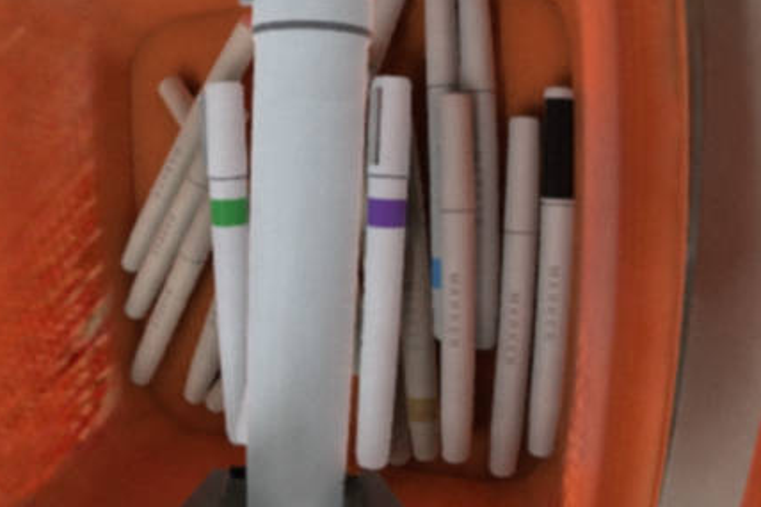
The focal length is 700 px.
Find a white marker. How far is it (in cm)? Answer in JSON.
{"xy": [304, 178], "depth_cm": 7.5}
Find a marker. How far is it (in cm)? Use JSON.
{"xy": [555, 317], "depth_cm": 22.4}
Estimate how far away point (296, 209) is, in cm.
7.6
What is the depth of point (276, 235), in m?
0.077
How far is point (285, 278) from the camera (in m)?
0.078
